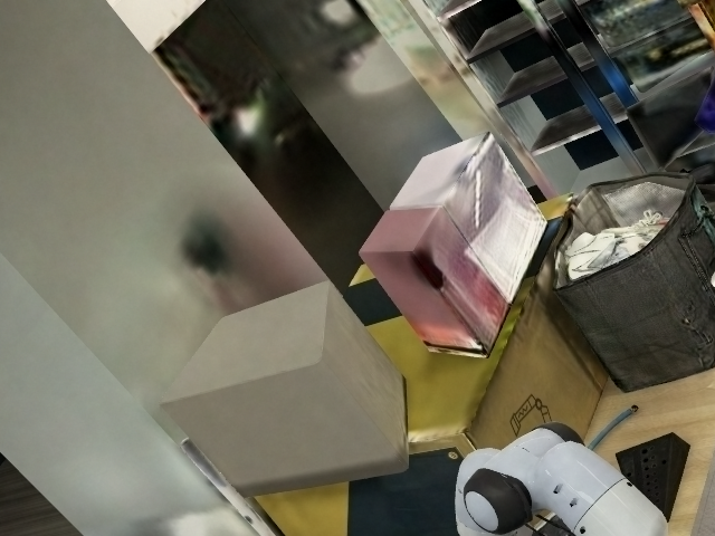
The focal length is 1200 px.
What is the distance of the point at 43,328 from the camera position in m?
2.585

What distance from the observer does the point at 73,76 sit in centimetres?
272.7

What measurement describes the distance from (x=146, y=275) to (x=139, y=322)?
0.382ft

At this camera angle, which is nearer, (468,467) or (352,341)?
(468,467)

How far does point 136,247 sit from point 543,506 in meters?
1.304

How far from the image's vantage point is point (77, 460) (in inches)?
113.56

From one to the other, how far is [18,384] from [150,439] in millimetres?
346

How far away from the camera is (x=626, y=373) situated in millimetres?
2619

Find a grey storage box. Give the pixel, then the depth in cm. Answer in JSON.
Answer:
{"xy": [288, 381], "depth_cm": 227.1}

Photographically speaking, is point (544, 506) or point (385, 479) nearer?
point (544, 506)

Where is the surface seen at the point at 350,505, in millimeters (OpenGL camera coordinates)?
(-16, -518, -2610)

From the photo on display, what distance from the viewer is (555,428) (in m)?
1.850

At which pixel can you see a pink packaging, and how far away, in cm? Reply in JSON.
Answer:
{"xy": [435, 271], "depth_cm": 236.9}

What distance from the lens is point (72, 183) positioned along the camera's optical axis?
104.16 inches

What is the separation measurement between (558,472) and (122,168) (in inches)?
56.43

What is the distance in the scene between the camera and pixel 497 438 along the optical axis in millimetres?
2373

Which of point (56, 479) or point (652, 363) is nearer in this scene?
point (652, 363)

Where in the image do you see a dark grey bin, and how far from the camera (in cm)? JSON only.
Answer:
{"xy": [667, 309], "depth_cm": 248.7}

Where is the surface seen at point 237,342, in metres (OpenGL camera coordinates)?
(-0.253, -0.157, -2.529)

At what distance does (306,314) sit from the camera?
2413 millimetres
